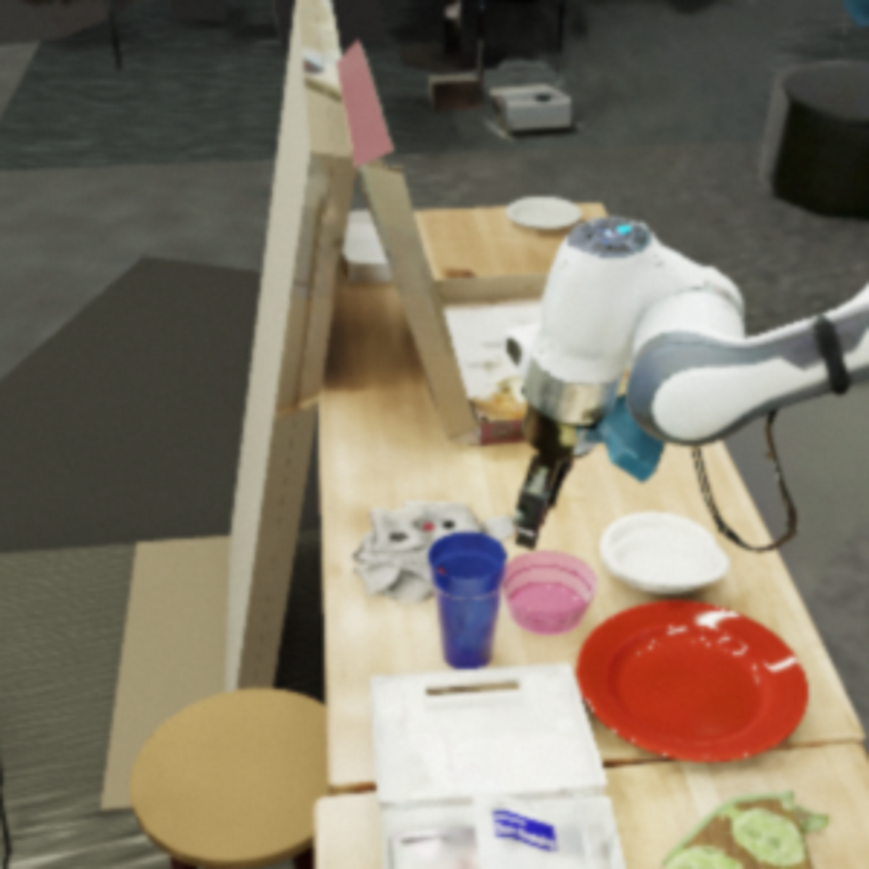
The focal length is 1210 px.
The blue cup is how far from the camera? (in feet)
4.4 ft
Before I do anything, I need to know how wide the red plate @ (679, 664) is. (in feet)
0.9 ft
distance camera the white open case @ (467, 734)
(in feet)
4.4 ft
